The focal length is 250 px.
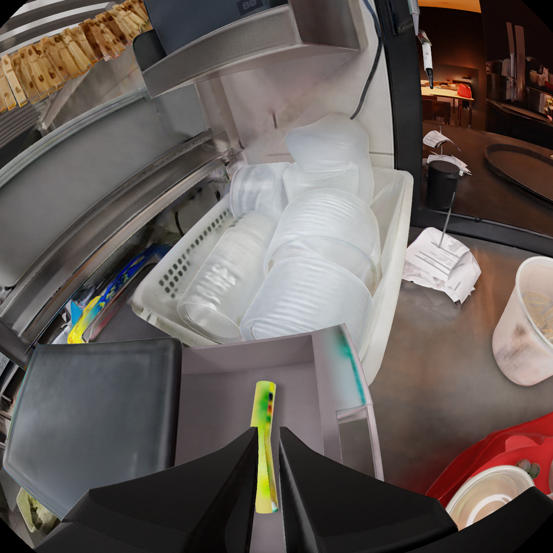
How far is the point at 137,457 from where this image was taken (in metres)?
0.11

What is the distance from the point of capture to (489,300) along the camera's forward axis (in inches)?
11.12

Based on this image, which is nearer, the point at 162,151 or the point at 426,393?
the point at 426,393

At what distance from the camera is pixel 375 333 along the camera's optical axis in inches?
7.40

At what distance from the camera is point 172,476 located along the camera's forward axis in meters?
0.03

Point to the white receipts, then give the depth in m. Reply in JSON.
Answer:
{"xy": [425, 255], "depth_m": 0.318}

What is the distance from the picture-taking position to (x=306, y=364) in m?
0.18

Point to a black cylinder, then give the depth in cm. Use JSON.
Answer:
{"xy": [442, 179], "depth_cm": 33.9}

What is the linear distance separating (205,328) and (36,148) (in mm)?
327

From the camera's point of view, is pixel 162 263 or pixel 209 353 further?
pixel 162 263

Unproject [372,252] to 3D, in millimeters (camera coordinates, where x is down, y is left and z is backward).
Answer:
(-24, -98, -245)

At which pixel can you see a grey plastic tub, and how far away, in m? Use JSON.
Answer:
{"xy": [79, 148], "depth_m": 0.227}

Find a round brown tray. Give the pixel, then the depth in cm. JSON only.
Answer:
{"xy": [539, 170], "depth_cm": 39.7}

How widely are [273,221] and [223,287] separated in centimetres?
14.5

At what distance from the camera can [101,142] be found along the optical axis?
0.25 m

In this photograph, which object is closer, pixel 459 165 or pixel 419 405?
pixel 419 405

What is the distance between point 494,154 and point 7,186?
1046mm

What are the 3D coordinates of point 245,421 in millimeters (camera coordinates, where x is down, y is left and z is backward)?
(105, 22, -163)

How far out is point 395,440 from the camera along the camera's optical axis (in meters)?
0.21

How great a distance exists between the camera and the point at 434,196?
37.0cm
